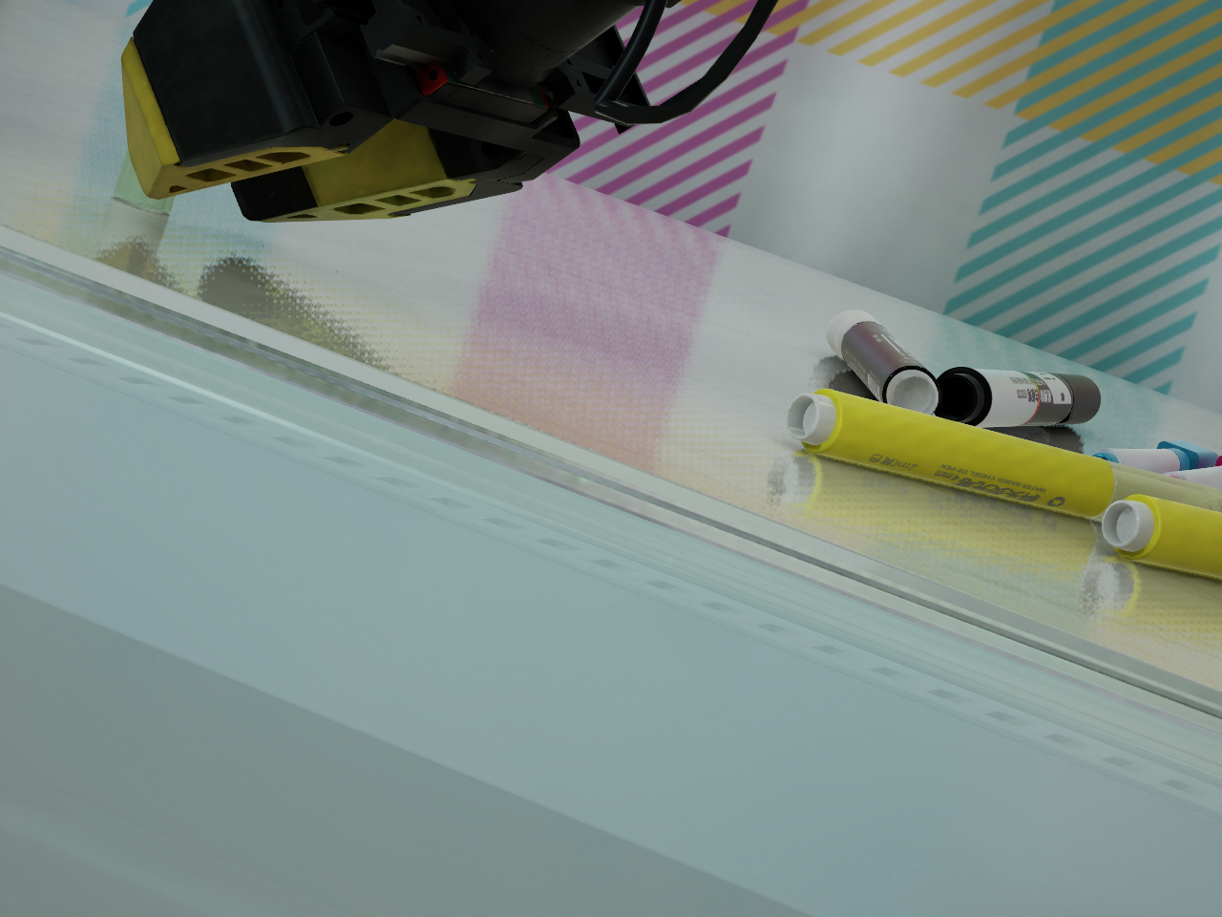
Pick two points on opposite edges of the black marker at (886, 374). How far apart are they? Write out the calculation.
Real span: about 1.5 cm
Edge pixels: (870, 391), (909, 352)
Span in the image = sqrt((909 - 870)^2 + (391 - 352)^2) = 55 px
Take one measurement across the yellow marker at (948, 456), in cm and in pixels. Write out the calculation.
Real span: about 1.5 cm
Edge pixels: (942, 483), (957, 422)
Span in the image = sqrt((957 - 942)^2 + (483 - 422)^2) = 63 px
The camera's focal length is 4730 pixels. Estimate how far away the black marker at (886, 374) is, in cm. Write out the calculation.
Distance = focal length * real span / span in the image = 4730 * 1.5 / 55 = 129.0 cm
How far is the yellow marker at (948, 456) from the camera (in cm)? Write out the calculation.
Distance = focal length * real span / span in the image = 4730 * 1.5 / 63 = 112.6 cm
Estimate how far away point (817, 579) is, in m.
0.91
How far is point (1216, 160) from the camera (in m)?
1.68
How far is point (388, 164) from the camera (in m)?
1.15
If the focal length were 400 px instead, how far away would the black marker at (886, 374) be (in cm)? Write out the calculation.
Distance = focal length * real span / span in the image = 400 * 1.5 / 55 = 10.9 cm
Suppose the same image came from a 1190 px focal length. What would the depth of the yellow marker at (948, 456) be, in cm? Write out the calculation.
Distance = focal length * real span / span in the image = 1190 * 1.5 / 63 = 28.3 cm
